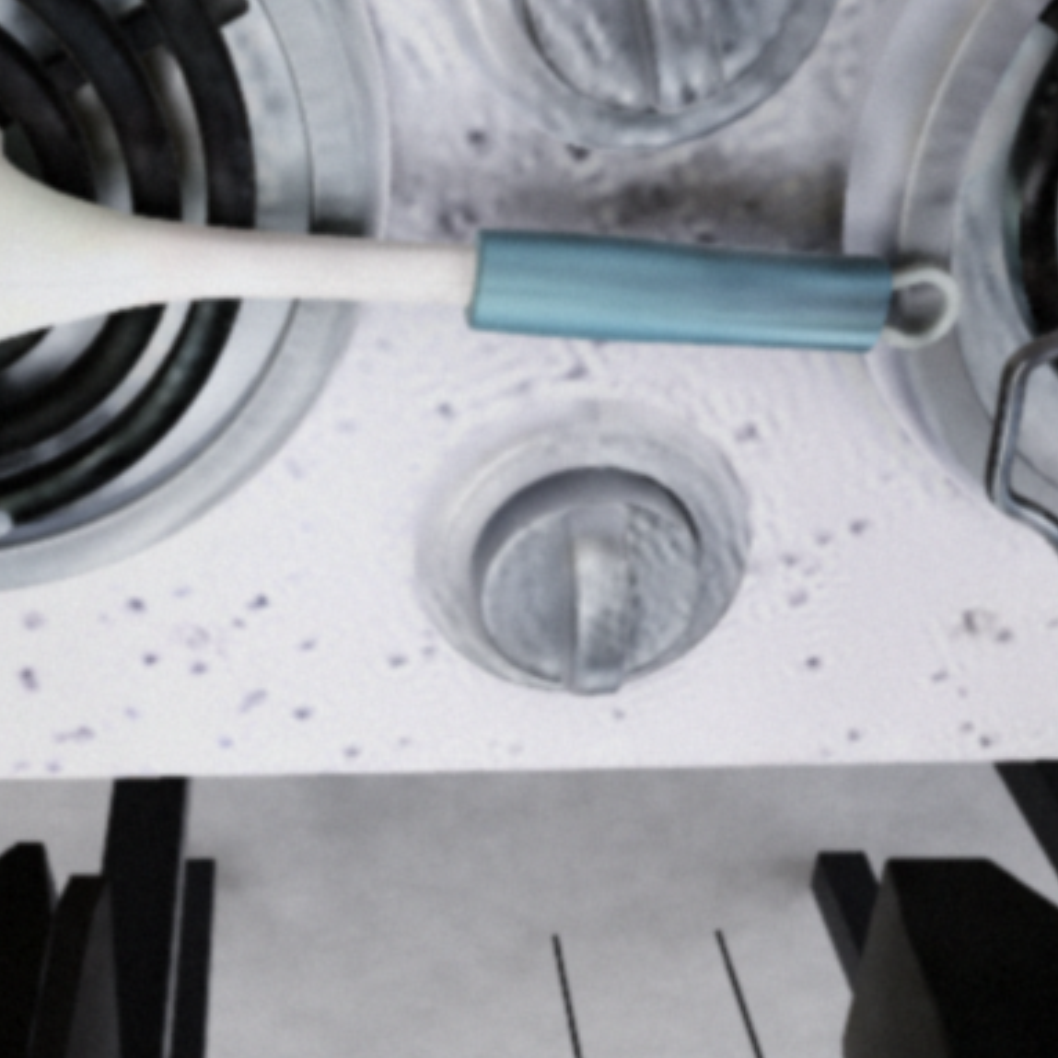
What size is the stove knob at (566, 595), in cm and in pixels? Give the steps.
Actual size ≈ 3.7 cm
Edge pixels: (505, 657), (668, 494)
Size in pixels = √((668 - 505)² + (657 - 494)²) = 231 px
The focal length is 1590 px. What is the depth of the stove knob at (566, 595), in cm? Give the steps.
Distance from the camera = focal length × actual size / size in pixels = 1590 × 3.7 / 231 = 25.5 cm
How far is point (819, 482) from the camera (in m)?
0.26
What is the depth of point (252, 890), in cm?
111.4
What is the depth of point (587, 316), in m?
0.21
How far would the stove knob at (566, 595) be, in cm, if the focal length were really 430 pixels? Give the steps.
Distance from the camera = focal length × actual size / size in pixels = 430 × 3.7 / 231 = 6.9 cm
